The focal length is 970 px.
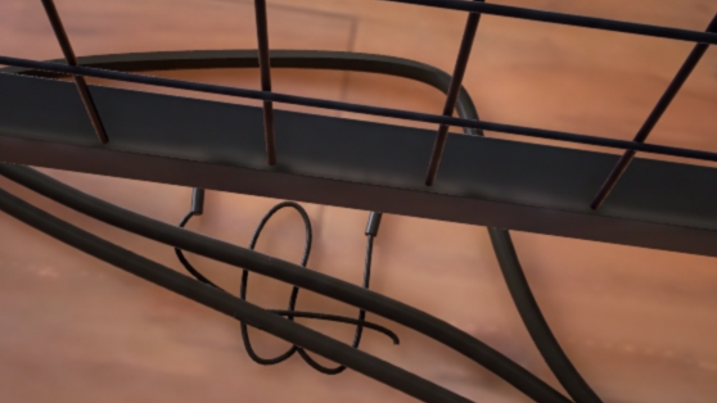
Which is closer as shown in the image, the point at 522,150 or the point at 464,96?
the point at 522,150

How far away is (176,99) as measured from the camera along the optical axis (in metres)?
0.411

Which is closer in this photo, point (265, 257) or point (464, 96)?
point (265, 257)

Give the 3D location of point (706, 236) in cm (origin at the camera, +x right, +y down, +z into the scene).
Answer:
(14.6, 1.5, 40.6)

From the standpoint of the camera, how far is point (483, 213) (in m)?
0.413

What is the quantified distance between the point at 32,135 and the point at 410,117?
163 mm

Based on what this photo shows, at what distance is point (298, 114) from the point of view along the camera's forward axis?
0.411 metres

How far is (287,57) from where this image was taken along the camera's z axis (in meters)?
0.525

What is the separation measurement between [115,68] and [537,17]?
0.303m

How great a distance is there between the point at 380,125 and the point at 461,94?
113 millimetres

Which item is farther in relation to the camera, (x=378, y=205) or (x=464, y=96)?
(x=464, y=96)

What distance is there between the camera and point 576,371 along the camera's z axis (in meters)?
0.461

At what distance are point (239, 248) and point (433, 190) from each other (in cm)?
11.9

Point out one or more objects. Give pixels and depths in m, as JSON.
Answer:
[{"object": "thin black cord", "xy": [280, 358], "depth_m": 0.466}, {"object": "black wire grid rack", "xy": [383, 164], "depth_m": 0.403}]

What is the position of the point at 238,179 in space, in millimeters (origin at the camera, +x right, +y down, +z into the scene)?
(-51, -10, 412)

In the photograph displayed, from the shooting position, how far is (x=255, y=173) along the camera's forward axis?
40.5 centimetres

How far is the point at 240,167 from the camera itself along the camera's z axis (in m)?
0.401

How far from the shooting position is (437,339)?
469mm
